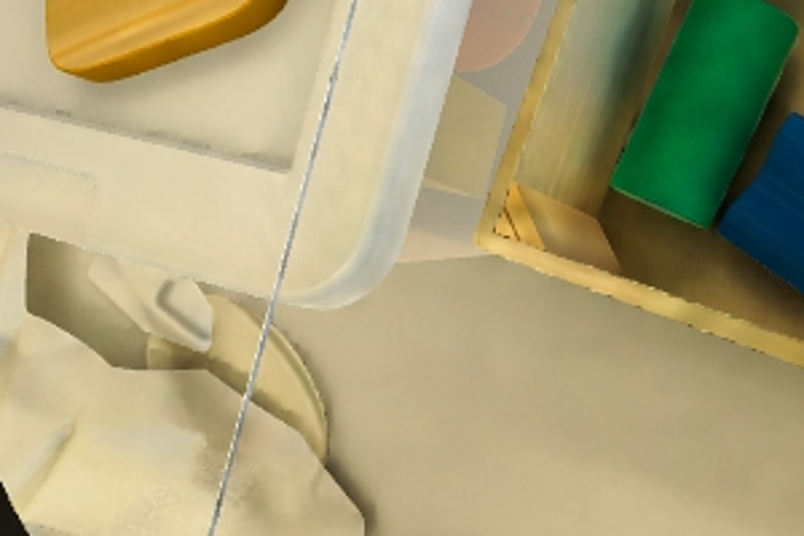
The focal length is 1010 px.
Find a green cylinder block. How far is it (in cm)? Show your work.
Position in the image: (727, 65)
Endpoints: (657, 80), (755, 126)
Size in the image = sqrt((755 - 657)**2 + (126 - 80)**2) = 108 px
True size ~ 2.8 cm
Depth = focal length * true size / size in the image = 1010 * 2.8 / 108 = 26.2 cm
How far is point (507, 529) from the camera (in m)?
0.298
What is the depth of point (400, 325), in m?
0.321
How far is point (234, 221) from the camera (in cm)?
20.0
